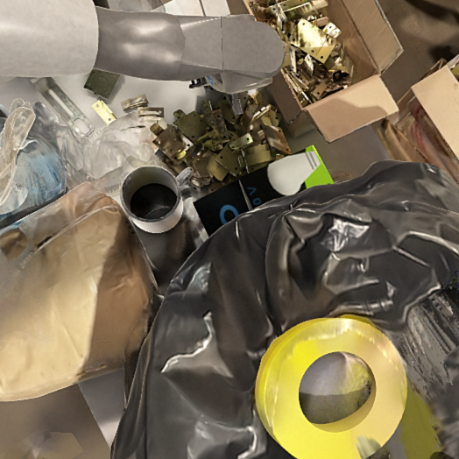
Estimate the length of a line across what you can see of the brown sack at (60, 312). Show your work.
Real span ~ 22.1 cm
Edges: (26, 216), (85, 380)
Apparent span = sqrt((85 - 26)**2 + (380 - 216)**2) = 174 px
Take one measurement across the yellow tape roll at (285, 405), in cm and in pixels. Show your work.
Real span ~ 15.0 cm
Edges: (254, 392), (407, 392)
Apparent span = 407 - 254 = 153 px
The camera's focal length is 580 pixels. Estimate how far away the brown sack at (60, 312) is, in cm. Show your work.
Depth = focal length * real span / apparent span = 580 * 22.1 / 174 = 73.7 cm
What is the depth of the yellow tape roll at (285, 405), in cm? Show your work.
Depth = focal length * real span / apparent span = 580 * 15.0 / 153 = 56.9 cm
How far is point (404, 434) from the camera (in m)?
0.643
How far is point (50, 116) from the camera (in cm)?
79.1
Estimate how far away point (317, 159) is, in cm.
85.1
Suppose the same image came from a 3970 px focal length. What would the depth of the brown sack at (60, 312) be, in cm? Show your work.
Depth = focal length * real span / apparent span = 3970 * 22.1 / 174 = 504.2 cm
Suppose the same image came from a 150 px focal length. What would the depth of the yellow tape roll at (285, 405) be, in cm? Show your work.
Depth = focal length * real span / apparent span = 150 * 15.0 / 153 = 14.7 cm
